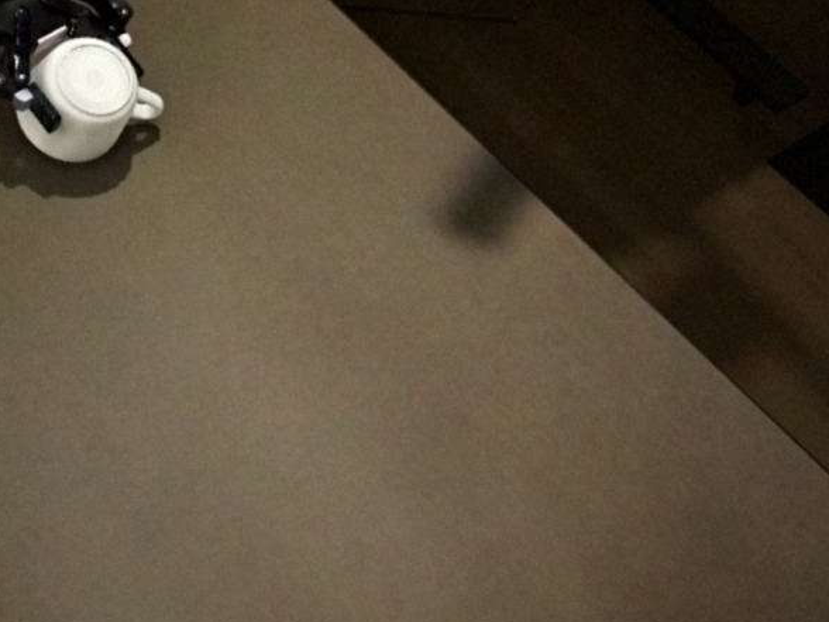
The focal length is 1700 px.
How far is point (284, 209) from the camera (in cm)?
141.1
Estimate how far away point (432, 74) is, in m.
2.862
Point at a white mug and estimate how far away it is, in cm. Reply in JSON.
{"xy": [88, 124], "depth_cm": 134.7}
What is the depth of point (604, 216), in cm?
271.4
